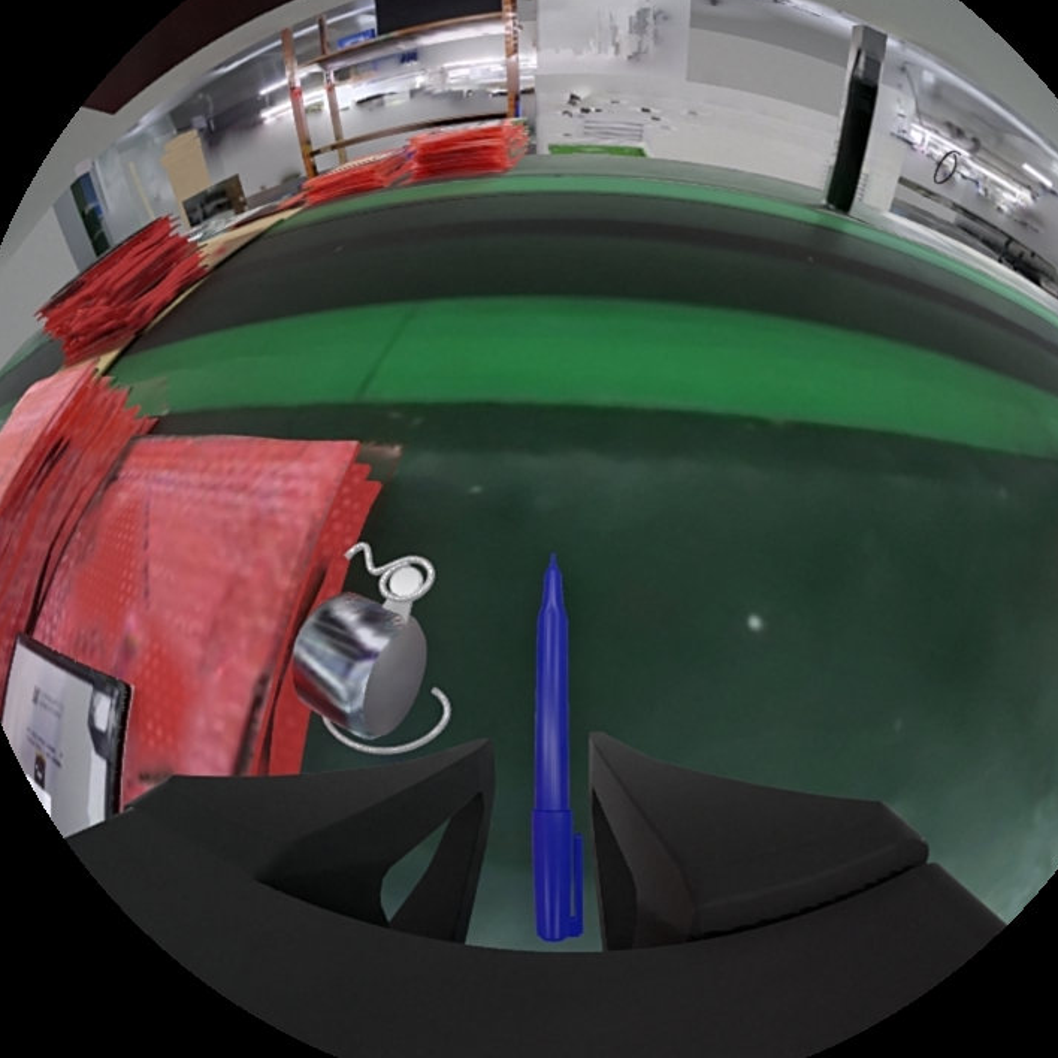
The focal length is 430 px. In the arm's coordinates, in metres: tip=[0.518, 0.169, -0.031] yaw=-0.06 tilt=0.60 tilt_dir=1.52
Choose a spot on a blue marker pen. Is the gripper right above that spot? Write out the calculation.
Blue marker pen: at (555, 686)
Where the gripper would land: (548, 761)
Error right in the picture ≈ 0.002 m
Error up in the picture ≈ 0.025 m
Picture right, in the arm's axes = (cos(yaw), sin(yaw)) = (cos(-0.06), sin(-0.06)) = (0.998, -0.060)
Picture up, in the arm's axes = (-sin(yaw), cos(yaw)) = (0.060, 0.998)
Move = error right × picture right + error up × picture up = 0.002 × (0.998, -0.060) + 0.025 × (0.060, 0.998) = (0.003, 0.025) m
New position = tip + move = (0.518, 0.169) + (0.003, 0.025) = (0.521, 0.194) m
Length of the move = √(0.003² + 0.025²) = 0.025 m
Lined up (within 0.02 m)? 0.025 ≥ 0.02, so no
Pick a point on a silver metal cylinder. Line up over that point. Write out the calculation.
Silver metal cylinder: at (347, 677)
Where the gripper would land: (548, 761)
Error right in the picture ≈ -0.052 m
Error up in the picture ≈ 0.016 m
Picture right, in the arm's axes = (cos(yaw), sin(yaw)) = (cos(-0.06), sin(-0.06)) = (0.998, -0.060)
Picture up, in the arm's axes = (-sin(yaw), cos(yaw)) = (0.060, 0.998)
Move = error right × picture right + error up × picture up = -0.052 × (0.998, -0.060) + 0.016 × (0.060, 0.998) = (-0.051, 0.019) m
New position = tip + move = (0.518, 0.169) + (-0.051, 0.019) = (0.467, 0.188) m
Length of the move = √((-0.051)² + 0.019²) = 0.054 m
Lined up already (within 0.02 m)? 0.054 ≥ 0.02, so no
